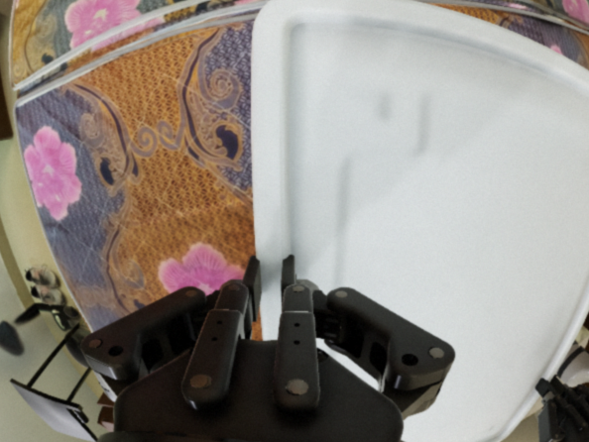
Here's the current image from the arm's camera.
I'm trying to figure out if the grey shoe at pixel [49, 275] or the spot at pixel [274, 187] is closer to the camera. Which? spot at pixel [274, 187]
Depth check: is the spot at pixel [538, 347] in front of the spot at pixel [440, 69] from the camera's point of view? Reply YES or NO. NO
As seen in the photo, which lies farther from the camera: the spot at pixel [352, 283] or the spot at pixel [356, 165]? spot at pixel [352, 283]
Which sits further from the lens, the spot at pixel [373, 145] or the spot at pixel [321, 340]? spot at pixel [321, 340]
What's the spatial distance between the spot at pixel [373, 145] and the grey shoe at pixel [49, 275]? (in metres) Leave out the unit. 1.821
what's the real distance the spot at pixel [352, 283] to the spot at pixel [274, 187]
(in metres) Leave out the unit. 0.078
